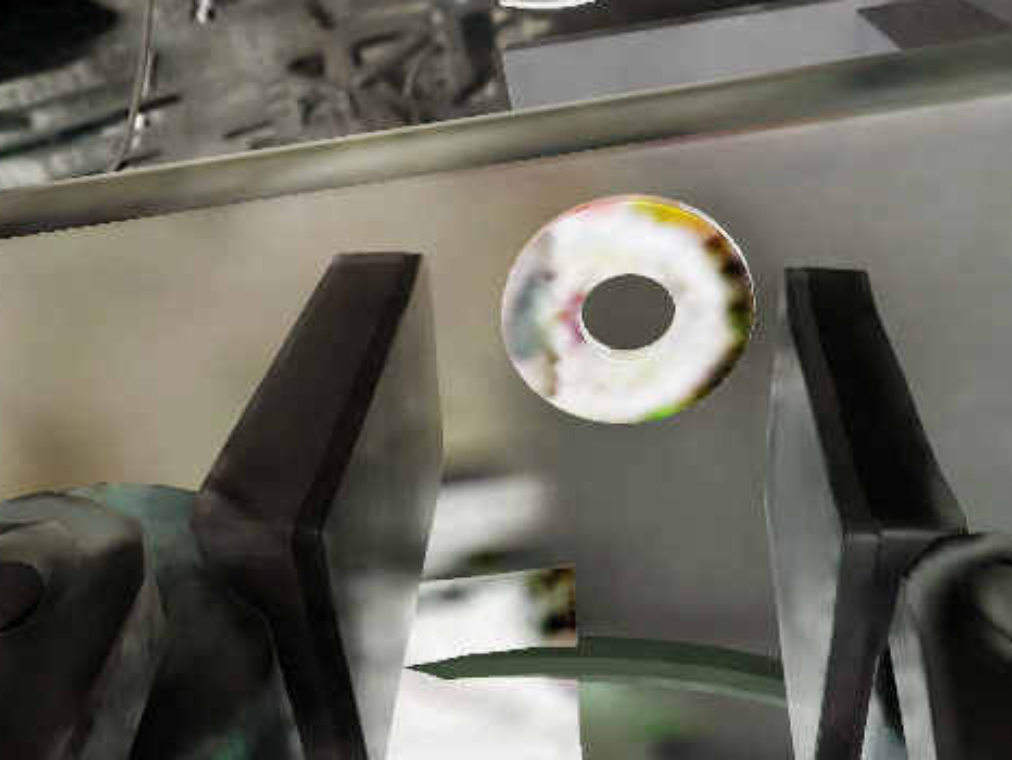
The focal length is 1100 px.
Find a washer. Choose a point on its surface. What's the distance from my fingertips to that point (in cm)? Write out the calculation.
Where the fingertips would meet: at (595, 375), depth ≈ 9.3 cm
Washer: at (672, 361), depth ≈ 9.7 cm
Ahead = object depth − fingertip depth = 9.7 − 9.3 = 0.4 cm
Right of the fingertips ≈ 0.7 cm
Down from the fingertips ≈ -0.1 cm
Distance = √(ahead² + right² + down²) = √(0.4² + 0.7² + (-0.1)²) = 0.8 cm
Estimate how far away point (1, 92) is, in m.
0.933
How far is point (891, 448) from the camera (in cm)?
6.4
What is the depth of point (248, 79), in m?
0.930
